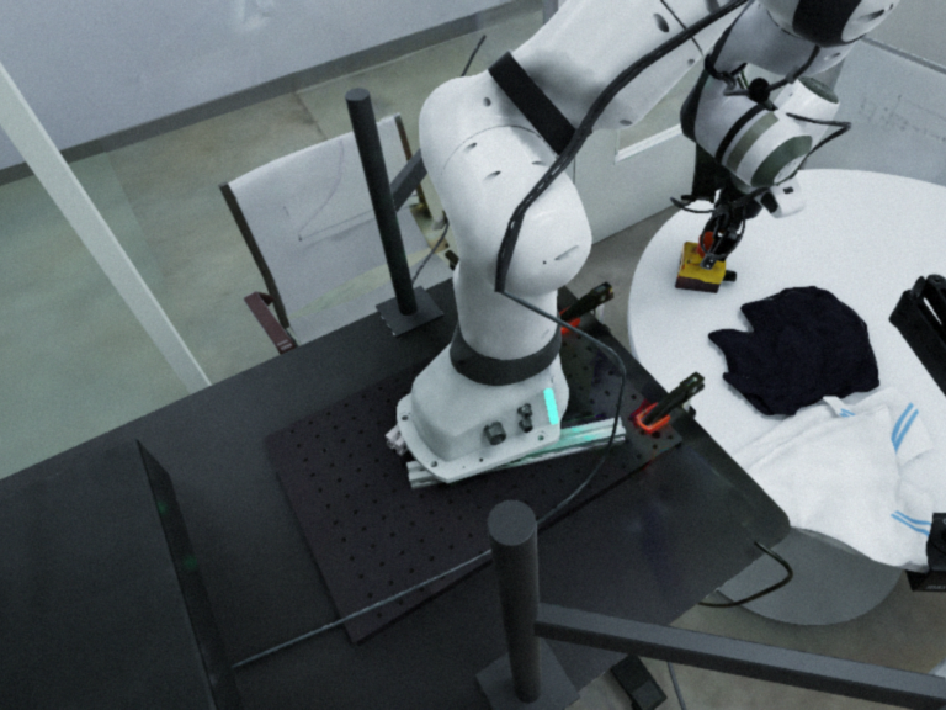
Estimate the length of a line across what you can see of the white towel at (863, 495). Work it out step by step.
Real size: about 25.1 cm
Opposite edges: (809, 408), (905, 563)
Size in the image = sqrt((905 - 809)^2 + (563 - 408)^2) = 182 px
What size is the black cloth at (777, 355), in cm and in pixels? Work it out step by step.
Real size: about 26.3 cm
Opposite edges: (724, 372), (866, 327)
Size in the image = sqrt((866 - 724)^2 + (372 - 327)^2) = 149 px
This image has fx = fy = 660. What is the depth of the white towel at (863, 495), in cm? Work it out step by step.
Depth = focal length * real size / size in the image = 660 * 25.1 / 182 = 91.0 cm
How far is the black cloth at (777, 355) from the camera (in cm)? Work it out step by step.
Depth = focal length * real size / size in the image = 660 * 26.3 / 149 = 116.5 cm
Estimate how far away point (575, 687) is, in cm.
66.9
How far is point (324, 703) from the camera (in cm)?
66.6
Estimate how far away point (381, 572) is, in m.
0.74
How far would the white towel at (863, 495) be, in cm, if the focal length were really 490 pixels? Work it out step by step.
Depth = focal length * real size / size in the image = 490 * 25.1 / 182 = 67.6 cm
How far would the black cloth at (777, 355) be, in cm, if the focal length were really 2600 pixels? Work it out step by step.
Depth = focal length * real size / size in the image = 2600 * 26.3 / 149 = 458.9 cm
